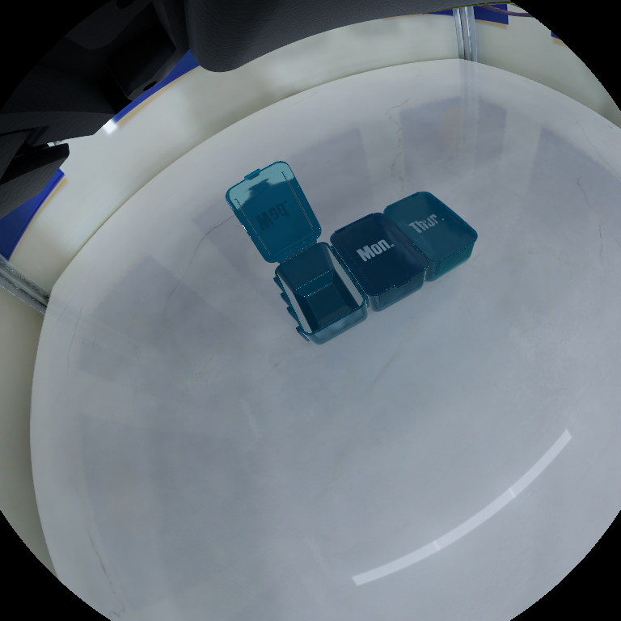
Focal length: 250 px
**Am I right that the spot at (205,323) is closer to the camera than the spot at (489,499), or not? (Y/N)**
N

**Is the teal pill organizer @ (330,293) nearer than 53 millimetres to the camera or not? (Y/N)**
N

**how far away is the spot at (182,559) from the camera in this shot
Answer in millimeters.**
80 millimetres

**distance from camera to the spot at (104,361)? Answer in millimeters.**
167 millimetres

